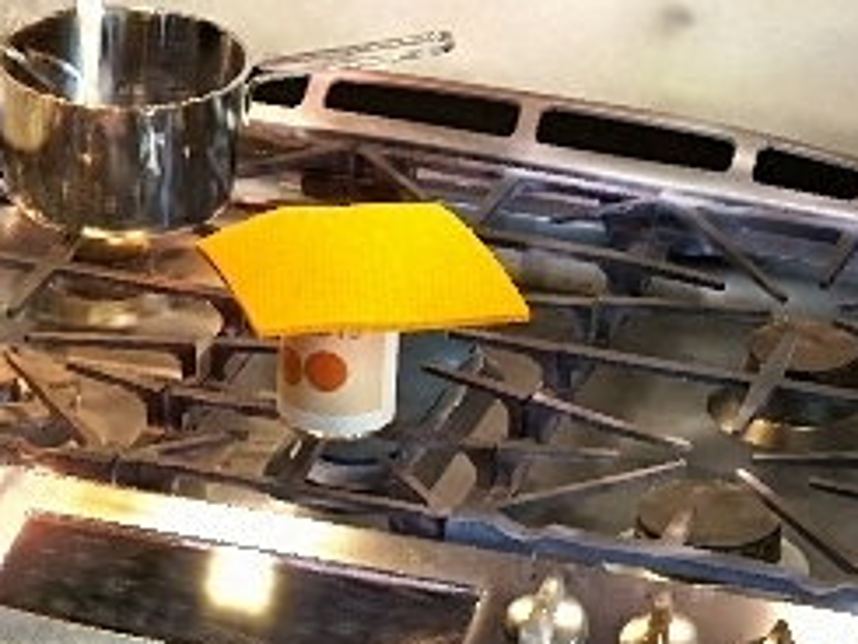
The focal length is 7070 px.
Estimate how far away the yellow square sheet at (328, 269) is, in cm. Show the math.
Real size ≈ 17.3 cm
Opposite edges: (217, 275), (496, 262)
Size in pixels = sqrt((496 - 217)^2 + (275 - 262)^2) = 279 px
Depth = focal length * real size / size in pixels = 7070 * 17.3 / 279 = 438.4 cm
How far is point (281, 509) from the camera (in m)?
4.466
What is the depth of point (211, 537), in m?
4.314
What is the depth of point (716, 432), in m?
4.565
